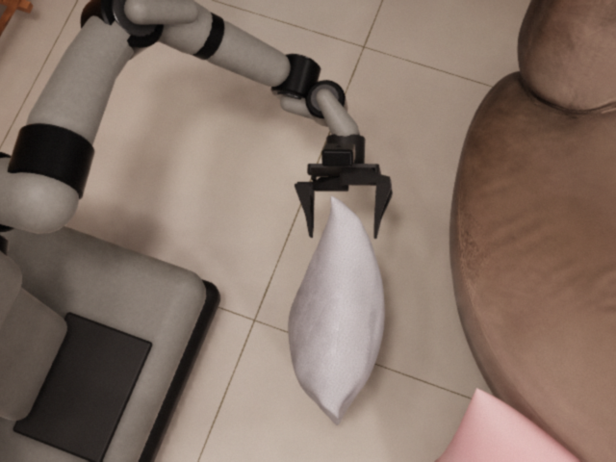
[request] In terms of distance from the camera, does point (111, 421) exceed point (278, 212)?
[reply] no
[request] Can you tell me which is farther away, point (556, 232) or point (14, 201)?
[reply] point (556, 232)
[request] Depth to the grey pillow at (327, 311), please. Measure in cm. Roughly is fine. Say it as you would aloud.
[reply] one hundred sixteen centimetres
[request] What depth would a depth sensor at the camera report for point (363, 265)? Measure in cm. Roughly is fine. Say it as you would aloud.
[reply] one hundred nineteen centimetres
